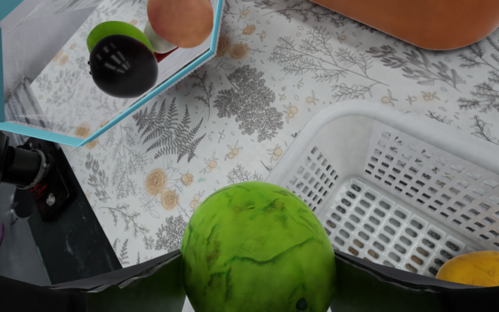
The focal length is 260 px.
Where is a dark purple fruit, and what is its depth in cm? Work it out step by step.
Position in the image: (110, 57)
Opposite edges: (124, 35), (124, 98)
Span in pixels = 98 - 35 = 63 px
Physical span ~ 6.3 cm
Distance from the camera = focal length * physical span / span in pixels = 260 * 6.3 / 63 = 26.0 cm
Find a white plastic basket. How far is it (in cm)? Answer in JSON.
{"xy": [361, 124], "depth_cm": 21.0}
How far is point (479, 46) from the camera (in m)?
0.280
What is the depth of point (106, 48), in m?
0.245
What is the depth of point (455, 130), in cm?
17.2
